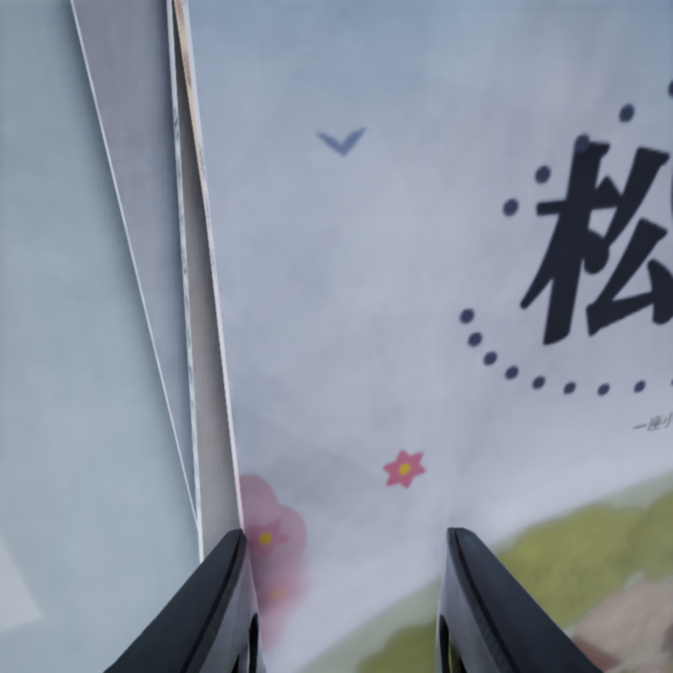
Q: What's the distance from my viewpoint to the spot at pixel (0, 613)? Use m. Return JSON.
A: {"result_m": 0.122}
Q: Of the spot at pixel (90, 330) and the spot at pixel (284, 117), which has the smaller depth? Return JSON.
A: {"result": "spot at pixel (284, 117)"}
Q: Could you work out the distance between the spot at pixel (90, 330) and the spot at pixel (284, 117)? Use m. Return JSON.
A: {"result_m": 0.056}
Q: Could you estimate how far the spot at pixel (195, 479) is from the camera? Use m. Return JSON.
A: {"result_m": 0.104}
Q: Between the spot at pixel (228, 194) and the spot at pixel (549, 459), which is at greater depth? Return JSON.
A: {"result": "spot at pixel (549, 459)"}
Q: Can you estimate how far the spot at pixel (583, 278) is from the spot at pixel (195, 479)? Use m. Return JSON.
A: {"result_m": 0.070}
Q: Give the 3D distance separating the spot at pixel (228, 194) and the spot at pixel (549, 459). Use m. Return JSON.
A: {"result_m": 0.071}
